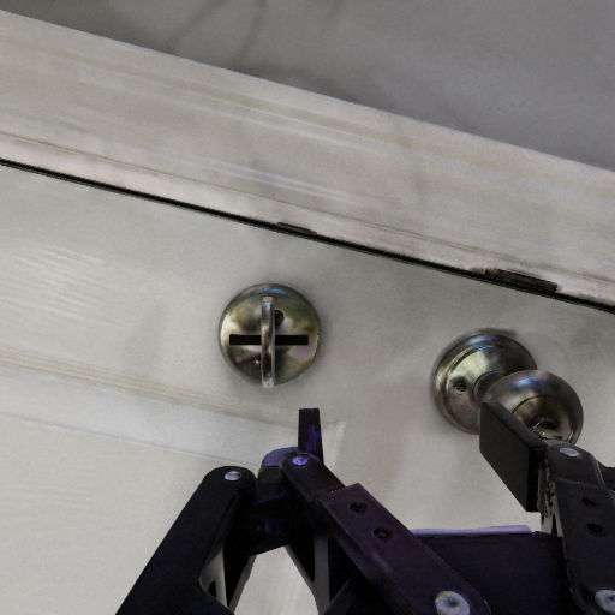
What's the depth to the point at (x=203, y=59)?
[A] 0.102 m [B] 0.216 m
B
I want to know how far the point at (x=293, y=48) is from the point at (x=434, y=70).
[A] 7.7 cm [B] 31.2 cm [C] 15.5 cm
A
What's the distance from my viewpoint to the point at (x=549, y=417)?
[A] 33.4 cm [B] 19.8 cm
B
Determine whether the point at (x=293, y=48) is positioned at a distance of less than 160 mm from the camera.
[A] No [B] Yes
A
